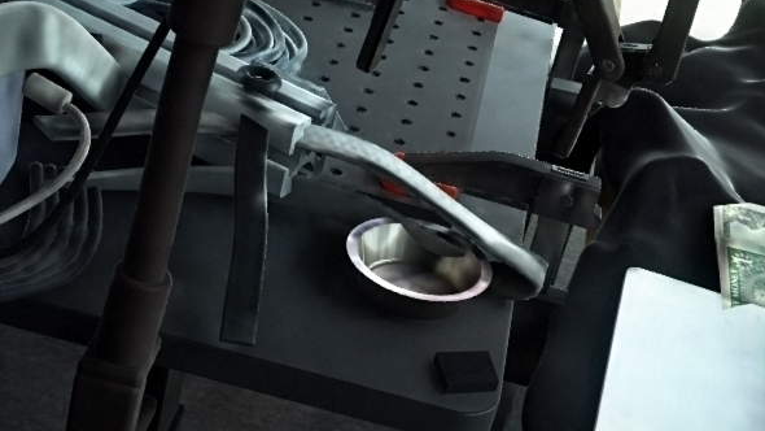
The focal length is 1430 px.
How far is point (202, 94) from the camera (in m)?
0.517
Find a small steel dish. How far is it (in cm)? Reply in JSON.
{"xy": [405, 292], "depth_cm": 62.4}
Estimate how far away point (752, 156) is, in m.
0.949
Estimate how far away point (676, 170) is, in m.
0.835
